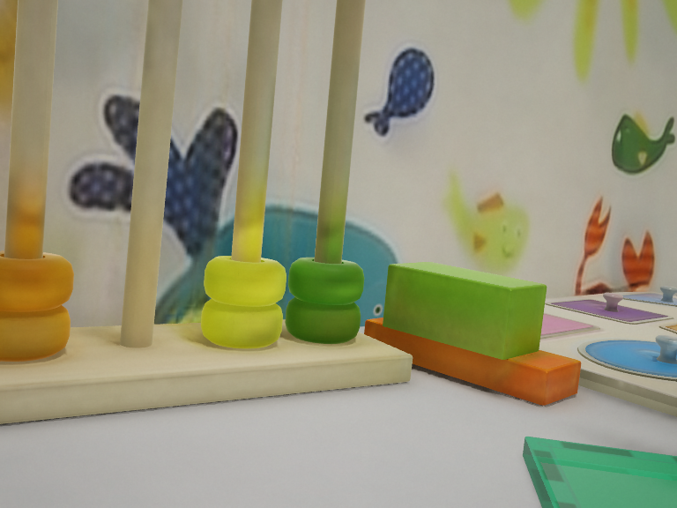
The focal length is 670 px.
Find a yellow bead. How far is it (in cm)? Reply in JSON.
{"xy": [269, 326], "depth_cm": 23.7}
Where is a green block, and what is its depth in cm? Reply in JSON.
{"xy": [494, 317], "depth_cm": 24.6}
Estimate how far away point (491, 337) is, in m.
0.247
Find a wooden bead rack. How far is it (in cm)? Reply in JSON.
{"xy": [158, 361], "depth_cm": 21.3}
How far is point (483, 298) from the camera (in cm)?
24.9
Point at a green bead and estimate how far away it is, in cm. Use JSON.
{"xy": [323, 283], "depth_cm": 24.8}
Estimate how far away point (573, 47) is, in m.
0.417
